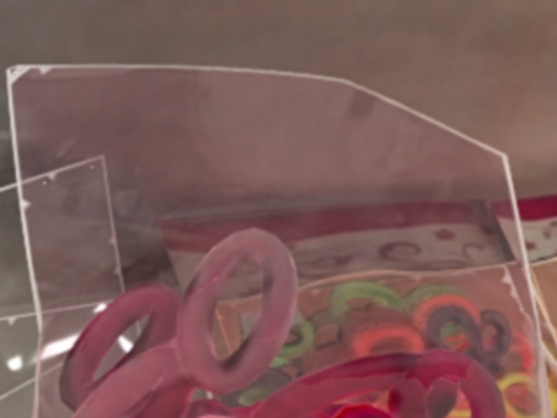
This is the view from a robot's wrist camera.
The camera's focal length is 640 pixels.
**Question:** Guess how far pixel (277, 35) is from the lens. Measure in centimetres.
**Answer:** 17.8 centimetres

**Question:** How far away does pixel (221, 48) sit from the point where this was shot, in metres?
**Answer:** 0.178 metres

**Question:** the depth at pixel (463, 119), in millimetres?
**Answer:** 221 millimetres

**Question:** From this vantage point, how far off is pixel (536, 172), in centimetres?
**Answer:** 25.5 centimetres

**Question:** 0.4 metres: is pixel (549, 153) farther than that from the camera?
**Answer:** No

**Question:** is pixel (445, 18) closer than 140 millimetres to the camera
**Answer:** No

